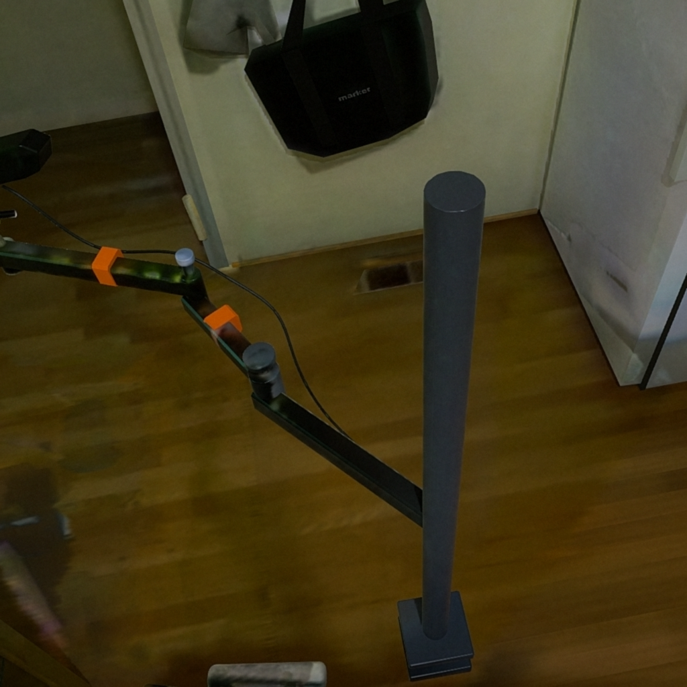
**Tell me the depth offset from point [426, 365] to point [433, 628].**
~15.8in

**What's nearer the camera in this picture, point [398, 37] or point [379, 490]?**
Point [379, 490]

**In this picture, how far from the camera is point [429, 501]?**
~24.9in

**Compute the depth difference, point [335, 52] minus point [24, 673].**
~17.8in

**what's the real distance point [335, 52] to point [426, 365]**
~64.6in

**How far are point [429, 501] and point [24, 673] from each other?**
~47.8in

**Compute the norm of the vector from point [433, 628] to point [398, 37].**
~60.1in

